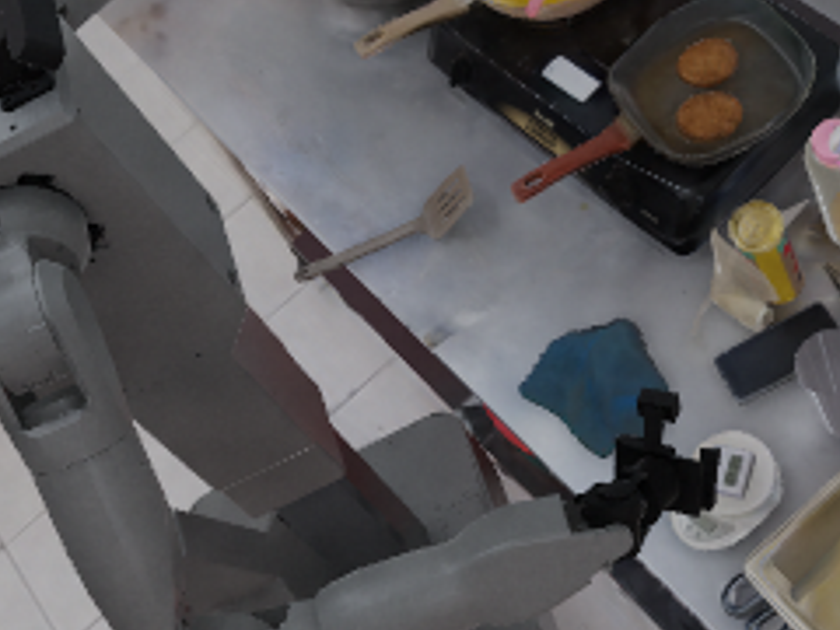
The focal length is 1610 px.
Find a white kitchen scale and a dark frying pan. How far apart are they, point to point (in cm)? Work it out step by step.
White kitchen scale: at (761, 488), depth ≈ 195.1 cm
Dark frying pan: at (652, 57), depth ≈ 223.3 cm
Difference across the image ≈ 54.8 cm
Depth difference = 223.3 - 195.1 = 28.2 cm
Total distance = √(difference across the image² + depth difference²) = √(54.8² + 28.2²) = 61.6 cm
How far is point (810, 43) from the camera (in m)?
2.208
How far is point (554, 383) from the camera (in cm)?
215.1
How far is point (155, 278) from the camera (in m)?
1.851
